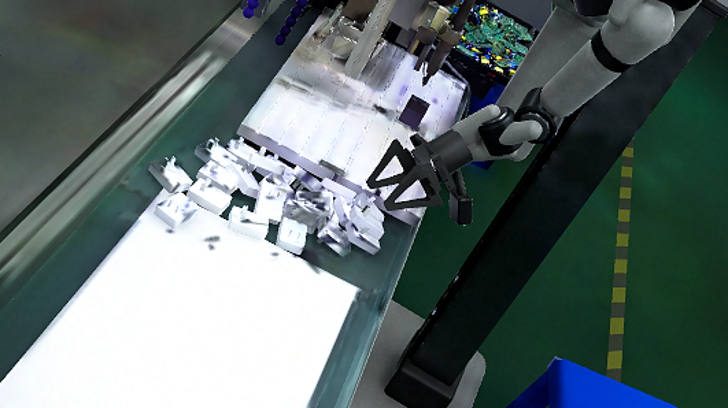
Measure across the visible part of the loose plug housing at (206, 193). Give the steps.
Actual span ≈ 5.6 cm
Endpoints: (194, 184), (226, 208)
Span in the image = √((226 - 194)² + (208 - 184)²) = 40 px
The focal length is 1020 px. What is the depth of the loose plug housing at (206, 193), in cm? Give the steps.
Depth = focal length × actual span / span in the image = 1020 × 5.6 / 40 = 142.8 cm
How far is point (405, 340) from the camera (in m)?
2.28
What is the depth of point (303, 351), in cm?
130.4
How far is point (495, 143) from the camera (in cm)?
143.9
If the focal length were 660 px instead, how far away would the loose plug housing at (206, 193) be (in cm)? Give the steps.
Depth = focal length × actual span / span in the image = 660 × 5.6 / 40 = 92.4 cm
